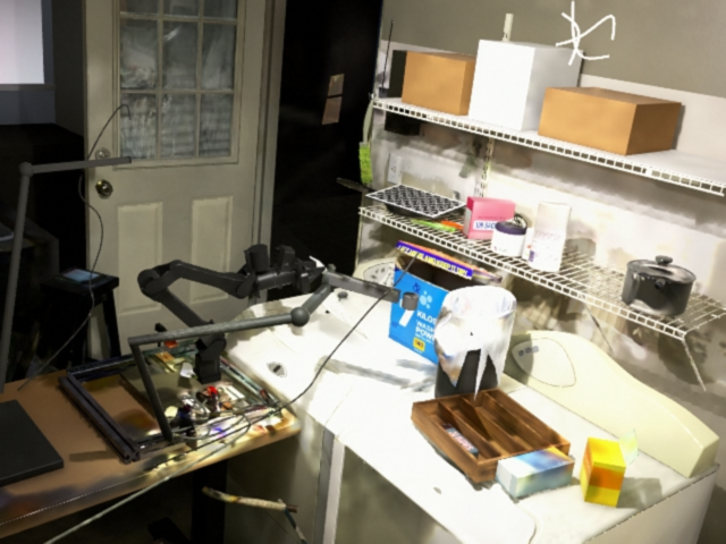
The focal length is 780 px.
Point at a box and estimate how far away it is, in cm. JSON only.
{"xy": [604, 124], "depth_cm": 208.4}
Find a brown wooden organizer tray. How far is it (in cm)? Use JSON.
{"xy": [494, 421], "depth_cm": 202.7}
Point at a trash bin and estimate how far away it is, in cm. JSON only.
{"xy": [473, 347], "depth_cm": 200.6}
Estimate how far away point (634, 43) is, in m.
2.285
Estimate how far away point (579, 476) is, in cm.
184.0
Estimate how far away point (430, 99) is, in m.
2.508
